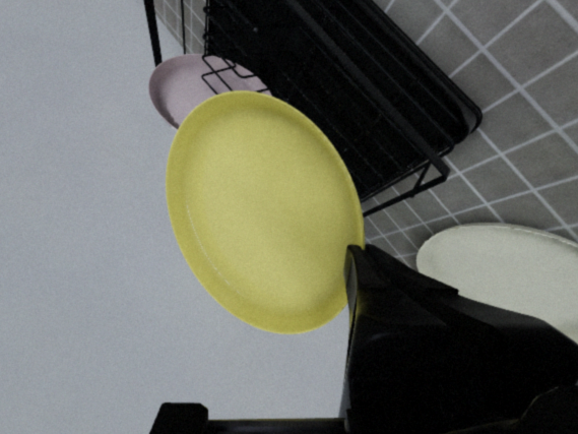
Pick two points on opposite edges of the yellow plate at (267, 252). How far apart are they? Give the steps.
Physical size ≈ 18.0 cm
Opposite edges: (208, 98), (322, 326)
Size in the image = sqrt((322 - 208)^2 + (326 - 98)^2) = 255 px
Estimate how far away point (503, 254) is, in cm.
25.1
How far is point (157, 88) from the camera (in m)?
0.29
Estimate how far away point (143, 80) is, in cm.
41.7
